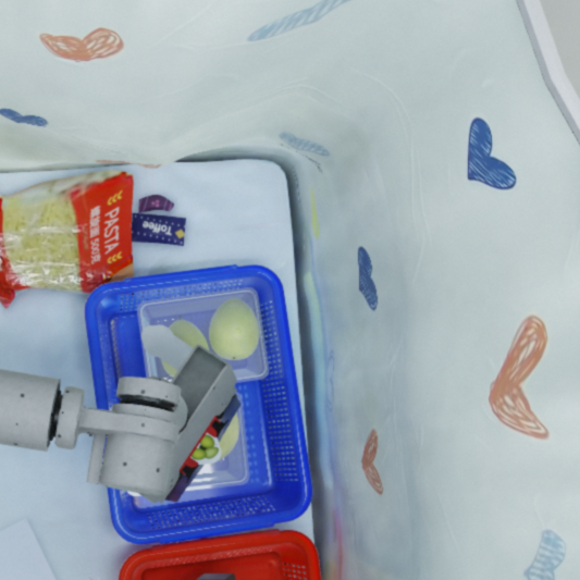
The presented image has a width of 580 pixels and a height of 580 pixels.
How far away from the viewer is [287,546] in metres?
1.78

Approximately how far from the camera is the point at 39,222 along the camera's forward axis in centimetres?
179.4

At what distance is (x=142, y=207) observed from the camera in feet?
6.13

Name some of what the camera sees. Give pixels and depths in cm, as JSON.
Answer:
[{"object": "blue plastic bin", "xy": [262, 466], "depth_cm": 186.0}]

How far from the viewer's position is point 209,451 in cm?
167.4

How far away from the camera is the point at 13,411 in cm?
123.4
